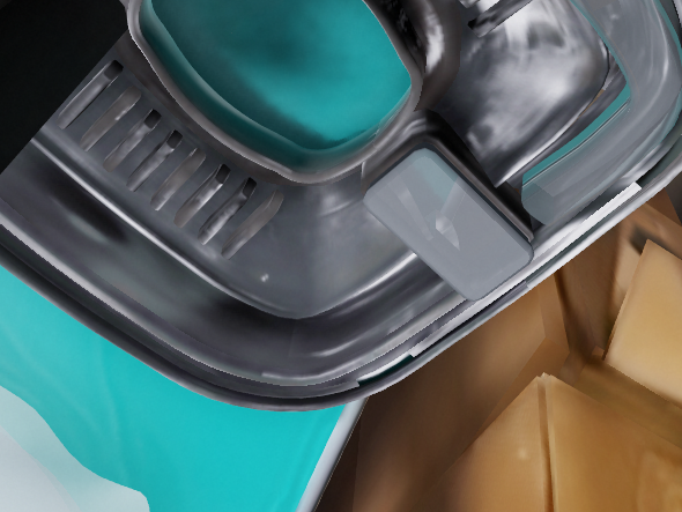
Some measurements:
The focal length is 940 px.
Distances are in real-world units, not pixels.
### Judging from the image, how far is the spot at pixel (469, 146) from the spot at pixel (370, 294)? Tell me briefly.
Around 41 mm.

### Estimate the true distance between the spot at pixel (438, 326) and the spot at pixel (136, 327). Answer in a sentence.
That's roughly 54 mm.

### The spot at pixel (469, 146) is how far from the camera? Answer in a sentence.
It's 162 mm away.

